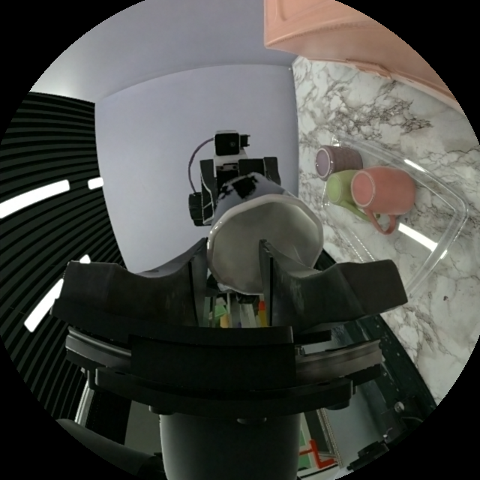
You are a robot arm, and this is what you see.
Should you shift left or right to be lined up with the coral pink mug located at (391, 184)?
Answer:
Right
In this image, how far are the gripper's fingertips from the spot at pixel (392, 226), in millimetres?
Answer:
293 mm
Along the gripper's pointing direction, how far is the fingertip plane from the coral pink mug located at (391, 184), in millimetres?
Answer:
83 mm
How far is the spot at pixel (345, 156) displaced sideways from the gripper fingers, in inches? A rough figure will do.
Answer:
9 in to the right
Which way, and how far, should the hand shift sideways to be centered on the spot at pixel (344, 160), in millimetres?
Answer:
225 mm to the right
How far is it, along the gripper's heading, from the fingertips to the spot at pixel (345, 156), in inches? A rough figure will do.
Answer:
9 in
